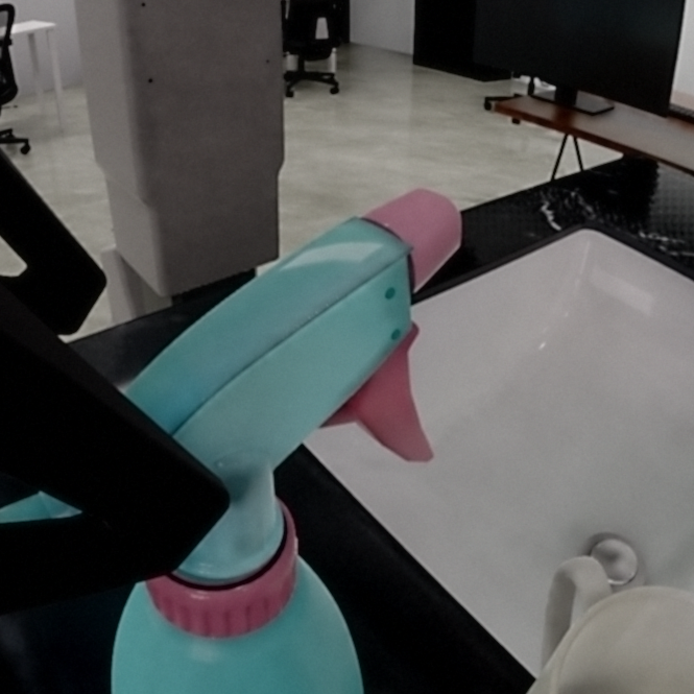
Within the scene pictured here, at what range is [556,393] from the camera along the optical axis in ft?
1.95

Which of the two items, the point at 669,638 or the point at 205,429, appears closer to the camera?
the point at 205,429

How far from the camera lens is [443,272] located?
48.8cm

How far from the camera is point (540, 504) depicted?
505mm

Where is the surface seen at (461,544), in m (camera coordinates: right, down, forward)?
(0.093, 0.152, 0.456)

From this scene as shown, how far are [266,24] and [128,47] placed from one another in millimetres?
155

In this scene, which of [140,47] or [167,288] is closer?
[140,47]

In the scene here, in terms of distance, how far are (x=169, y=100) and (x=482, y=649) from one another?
536 millimetres

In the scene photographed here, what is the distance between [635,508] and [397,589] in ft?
1.09

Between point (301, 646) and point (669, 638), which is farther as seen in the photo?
point (669, 638)

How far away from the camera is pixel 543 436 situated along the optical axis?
1.849 ft

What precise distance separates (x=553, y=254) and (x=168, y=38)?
1.417 ft

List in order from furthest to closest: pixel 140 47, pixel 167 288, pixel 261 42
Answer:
pixel 167 288, pixel 261 42, pixel 140 47

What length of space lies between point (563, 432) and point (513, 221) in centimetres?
20.6

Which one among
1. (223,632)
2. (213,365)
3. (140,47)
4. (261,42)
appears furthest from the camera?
(261,42)

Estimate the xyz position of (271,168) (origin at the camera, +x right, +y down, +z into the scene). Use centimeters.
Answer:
(-8.2, -20.3, 67.1)

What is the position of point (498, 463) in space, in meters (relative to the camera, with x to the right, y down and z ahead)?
(0.139, 0.105, 0.538)

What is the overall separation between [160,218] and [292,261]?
0.56 m

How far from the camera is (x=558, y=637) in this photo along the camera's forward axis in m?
0.21

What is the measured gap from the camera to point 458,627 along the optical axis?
0.805 ft

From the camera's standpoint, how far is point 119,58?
503 mm

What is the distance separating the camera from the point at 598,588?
0.601 ft

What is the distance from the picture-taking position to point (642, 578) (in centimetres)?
44.0
